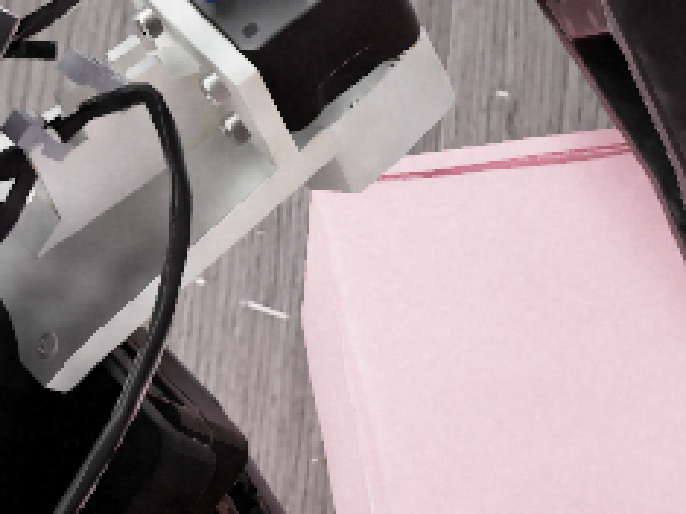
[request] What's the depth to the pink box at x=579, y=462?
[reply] roughly 1.175 meters
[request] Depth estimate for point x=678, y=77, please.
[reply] roughly 1.169 meters
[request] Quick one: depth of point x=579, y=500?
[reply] roughly 1.168 meters
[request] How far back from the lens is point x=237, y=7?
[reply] roughly 1.044 meters
